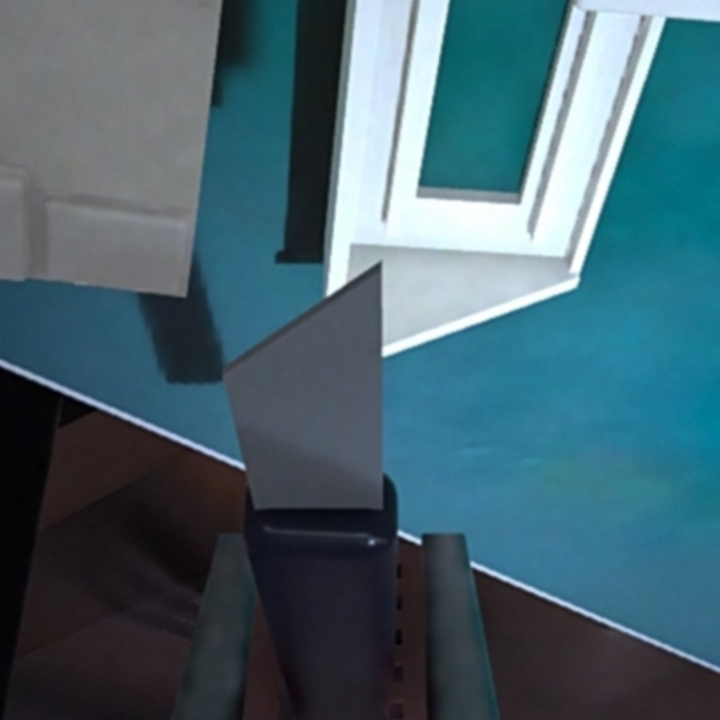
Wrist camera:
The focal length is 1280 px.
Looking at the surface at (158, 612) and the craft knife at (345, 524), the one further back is the surface at (158, 612).
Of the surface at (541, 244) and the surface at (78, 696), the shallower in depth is the surface at (541, 244).
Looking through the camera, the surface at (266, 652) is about 11.2 centimeters away.
